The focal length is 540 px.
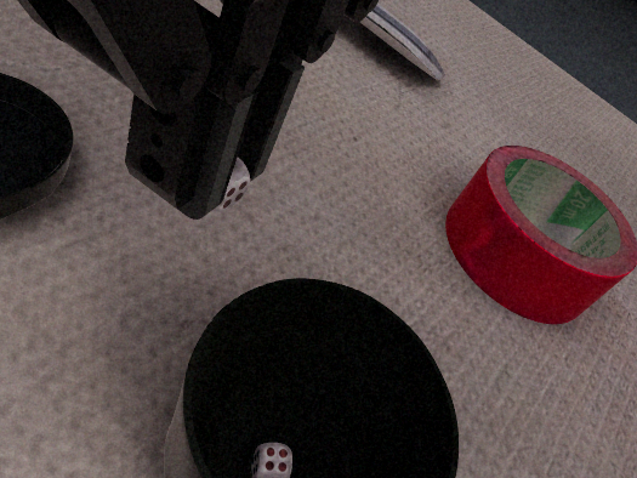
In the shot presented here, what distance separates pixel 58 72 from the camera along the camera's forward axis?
0.943ft

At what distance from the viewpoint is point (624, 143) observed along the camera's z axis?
498mm

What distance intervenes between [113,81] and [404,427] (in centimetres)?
23.7

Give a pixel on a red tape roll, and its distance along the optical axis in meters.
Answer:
(513, 216), 0.266 meters

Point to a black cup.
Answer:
(285,356)

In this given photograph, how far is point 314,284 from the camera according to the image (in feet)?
0.550

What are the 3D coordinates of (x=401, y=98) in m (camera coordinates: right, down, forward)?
(0.064, -0.108, 0.398)

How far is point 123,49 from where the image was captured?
0.211ft

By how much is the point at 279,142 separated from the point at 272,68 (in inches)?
7.83

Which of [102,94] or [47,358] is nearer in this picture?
[47,358]

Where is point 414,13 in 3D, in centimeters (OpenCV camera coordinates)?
(9.8, -22.8, 52.0)

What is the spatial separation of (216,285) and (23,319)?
0.070m

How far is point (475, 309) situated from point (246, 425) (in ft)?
0.453

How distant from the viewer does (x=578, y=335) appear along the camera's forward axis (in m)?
0.295

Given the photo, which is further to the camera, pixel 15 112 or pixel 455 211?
pixel 455 211

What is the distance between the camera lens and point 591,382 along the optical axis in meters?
0.276

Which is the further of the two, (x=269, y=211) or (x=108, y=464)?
(x=269, y=211)

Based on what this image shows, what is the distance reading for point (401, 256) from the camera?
287 millimetres

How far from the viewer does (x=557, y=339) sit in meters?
0.288
